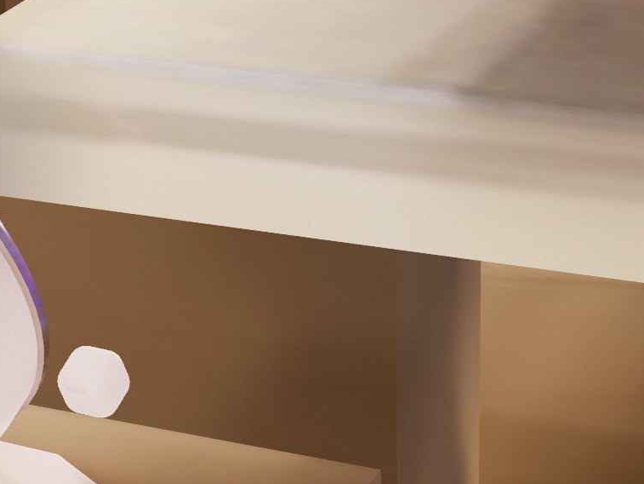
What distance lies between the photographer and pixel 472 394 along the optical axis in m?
0.593

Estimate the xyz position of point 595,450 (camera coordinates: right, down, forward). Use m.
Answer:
(0.075, 0.057, 0.641)

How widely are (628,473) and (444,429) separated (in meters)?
0.087

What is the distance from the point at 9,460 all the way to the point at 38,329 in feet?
0.154

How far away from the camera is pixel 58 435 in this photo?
0.466m

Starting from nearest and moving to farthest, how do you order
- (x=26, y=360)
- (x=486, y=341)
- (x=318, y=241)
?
1. (x=26, y=360)
2. (x=318, y=241)
3. (x=486, y=341)

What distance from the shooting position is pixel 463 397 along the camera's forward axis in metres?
0.581

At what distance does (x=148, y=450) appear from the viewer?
18.10 inches

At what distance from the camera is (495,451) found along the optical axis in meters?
0.641

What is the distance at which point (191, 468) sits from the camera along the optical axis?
17.82 inches

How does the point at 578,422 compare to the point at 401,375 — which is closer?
the point at 401,375

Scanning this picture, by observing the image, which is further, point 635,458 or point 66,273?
point 635,458

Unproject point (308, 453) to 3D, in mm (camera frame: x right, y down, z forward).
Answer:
(-3, 47, 520)

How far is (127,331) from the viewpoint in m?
0.524

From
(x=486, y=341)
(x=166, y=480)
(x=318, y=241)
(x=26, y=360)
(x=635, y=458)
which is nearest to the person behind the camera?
(x=26, y=360)

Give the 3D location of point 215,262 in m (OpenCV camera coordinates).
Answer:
(-0.023, 0.004, 0.509)

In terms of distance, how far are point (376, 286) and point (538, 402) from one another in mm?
181

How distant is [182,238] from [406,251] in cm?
4.9

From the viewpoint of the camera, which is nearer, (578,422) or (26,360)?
(26,360)

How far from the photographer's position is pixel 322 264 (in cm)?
50.1

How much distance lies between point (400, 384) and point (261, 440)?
36mm

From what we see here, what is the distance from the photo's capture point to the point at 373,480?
0.447 m

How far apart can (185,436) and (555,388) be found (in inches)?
9.11
